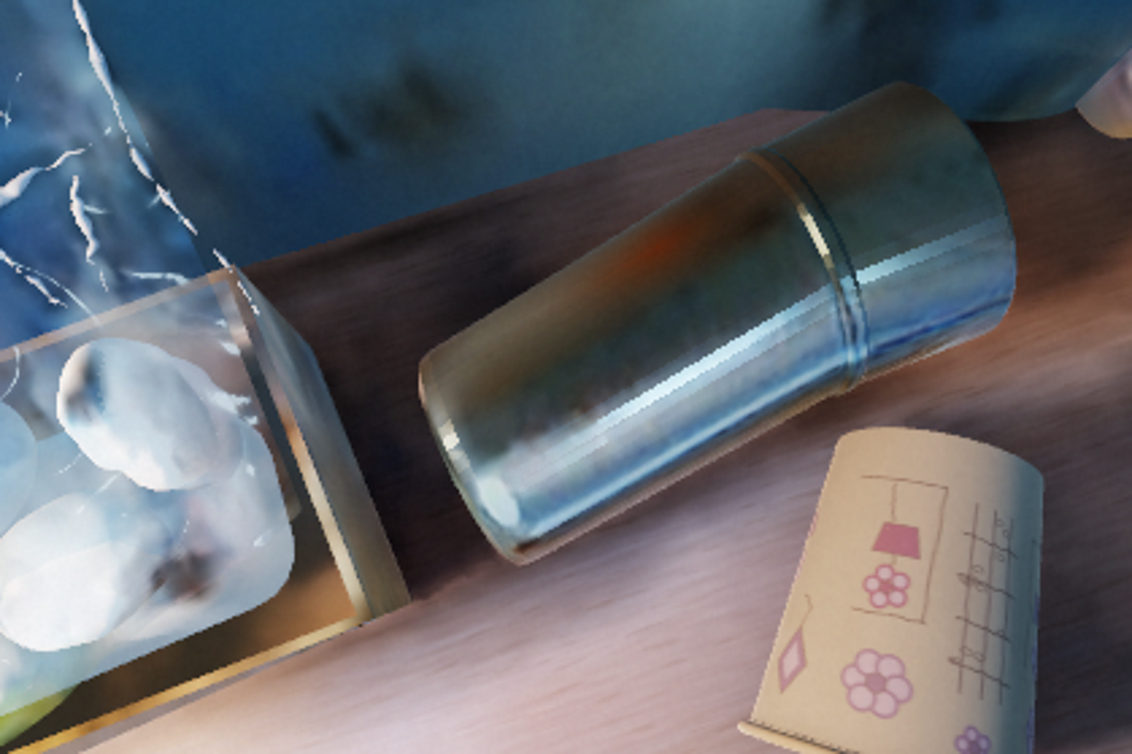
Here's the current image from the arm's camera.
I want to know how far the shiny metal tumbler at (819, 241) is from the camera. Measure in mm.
Maybe 206 mm.
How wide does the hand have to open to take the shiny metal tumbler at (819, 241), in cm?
Something like 6.7 cm.
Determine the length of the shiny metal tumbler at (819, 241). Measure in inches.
I'd guess 4.5 in.
